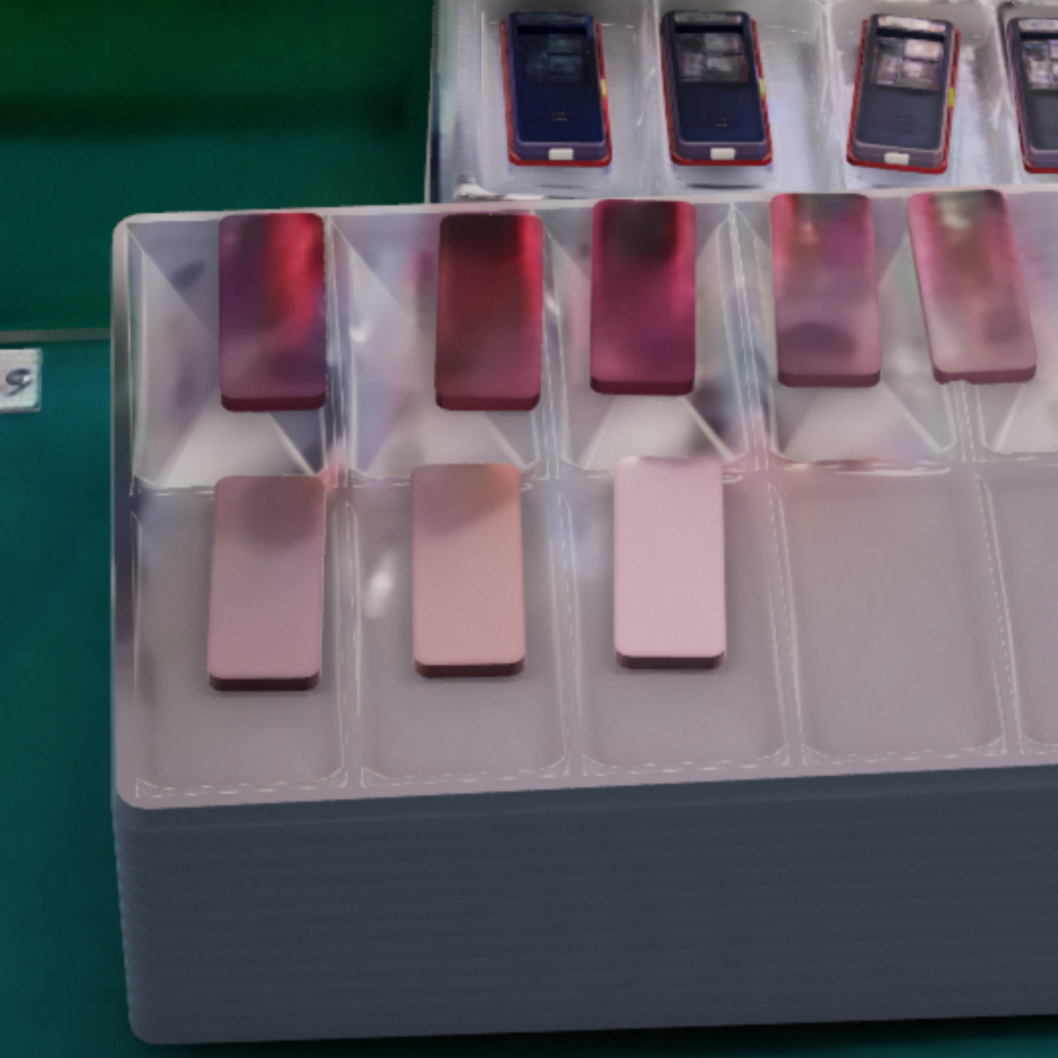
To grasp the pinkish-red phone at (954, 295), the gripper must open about 0.05 m.
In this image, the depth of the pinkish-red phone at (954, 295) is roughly 2.33 m.
